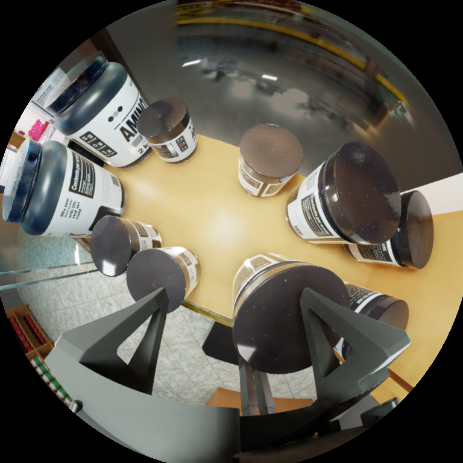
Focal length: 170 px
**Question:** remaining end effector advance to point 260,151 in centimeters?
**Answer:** Roughly 15.0 centimetres.

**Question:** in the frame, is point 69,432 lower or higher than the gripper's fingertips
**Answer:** Point 69,432 is lower in the frame.

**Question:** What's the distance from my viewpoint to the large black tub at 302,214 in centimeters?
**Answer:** About 22.4 centimetres.

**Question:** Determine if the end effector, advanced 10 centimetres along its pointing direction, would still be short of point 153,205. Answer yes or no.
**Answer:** Yes

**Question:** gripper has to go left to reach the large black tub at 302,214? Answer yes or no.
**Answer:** No

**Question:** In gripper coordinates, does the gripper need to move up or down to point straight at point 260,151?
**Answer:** For pointing at point 260,151, the required vertical shift in the gripper's own frame is up.

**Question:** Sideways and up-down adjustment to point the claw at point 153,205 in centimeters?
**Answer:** 16.7 centimetres to the left and 0.8 centimetres up in the gripper's own frame.

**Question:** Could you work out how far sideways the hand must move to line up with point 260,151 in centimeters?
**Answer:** For point 260,151: 3.6 centimetres to the right.

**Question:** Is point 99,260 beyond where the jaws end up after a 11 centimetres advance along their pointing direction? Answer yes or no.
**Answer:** No

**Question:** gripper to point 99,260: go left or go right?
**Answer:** Left, I think.

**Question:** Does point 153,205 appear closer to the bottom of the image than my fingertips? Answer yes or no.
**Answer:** No.

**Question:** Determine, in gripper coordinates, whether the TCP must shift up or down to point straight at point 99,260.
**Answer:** To aim directly at point 99,260, the end effector must shift, in its own frame, down.

